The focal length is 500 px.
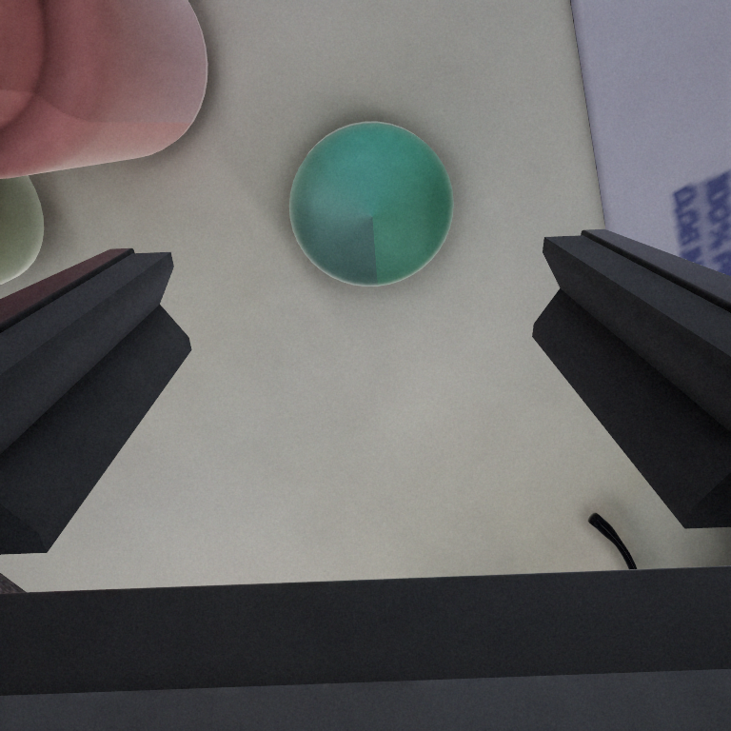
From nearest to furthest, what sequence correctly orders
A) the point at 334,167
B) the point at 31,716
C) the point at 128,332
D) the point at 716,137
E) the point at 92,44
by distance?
the point at 31,716 < the point at 128,332 < the point at 92,44 < the point at 334,167 < the point at 716,137

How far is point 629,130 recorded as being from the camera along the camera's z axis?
227 mm

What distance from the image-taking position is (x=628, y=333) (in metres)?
0.072

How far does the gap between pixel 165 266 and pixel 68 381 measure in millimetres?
34

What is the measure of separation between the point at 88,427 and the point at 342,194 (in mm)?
156

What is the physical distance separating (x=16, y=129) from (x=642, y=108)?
0.788 feet

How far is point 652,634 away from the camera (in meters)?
0.022

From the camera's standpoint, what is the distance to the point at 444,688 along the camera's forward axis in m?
0.020

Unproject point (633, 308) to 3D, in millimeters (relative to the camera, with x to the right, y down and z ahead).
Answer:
(35, -7, 65)

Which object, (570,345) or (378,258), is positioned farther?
(378,258)

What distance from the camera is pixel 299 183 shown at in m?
0.208

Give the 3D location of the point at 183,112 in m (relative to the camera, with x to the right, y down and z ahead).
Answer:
(-0.073, -0.101, 0.198)

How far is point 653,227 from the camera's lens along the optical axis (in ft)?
0.807

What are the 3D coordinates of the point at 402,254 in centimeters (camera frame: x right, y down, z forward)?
(1.6, -4.8, 21.4)

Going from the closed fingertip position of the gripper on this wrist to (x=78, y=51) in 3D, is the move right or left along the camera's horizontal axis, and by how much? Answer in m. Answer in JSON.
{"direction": "left", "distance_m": 0.068}

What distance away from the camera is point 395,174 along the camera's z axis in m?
0.199

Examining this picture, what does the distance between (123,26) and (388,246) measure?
115 mm

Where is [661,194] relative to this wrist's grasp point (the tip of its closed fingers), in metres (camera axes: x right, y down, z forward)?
(0.144, -0.063, 0.128)

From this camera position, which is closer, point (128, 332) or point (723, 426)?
point (723, 426)

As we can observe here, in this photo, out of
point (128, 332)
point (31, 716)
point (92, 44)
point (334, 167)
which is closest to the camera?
point (31, 716)

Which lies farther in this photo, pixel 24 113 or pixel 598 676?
pixel 24 113

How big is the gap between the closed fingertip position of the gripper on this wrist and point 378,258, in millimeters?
107

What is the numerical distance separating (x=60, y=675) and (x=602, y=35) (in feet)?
0.881

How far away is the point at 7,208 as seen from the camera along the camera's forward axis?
0.201 metres

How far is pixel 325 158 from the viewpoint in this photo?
200 mm

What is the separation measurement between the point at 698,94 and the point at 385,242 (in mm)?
156

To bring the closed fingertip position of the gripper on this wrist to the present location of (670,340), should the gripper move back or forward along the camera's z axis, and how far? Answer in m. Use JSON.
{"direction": "back", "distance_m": 0.053}
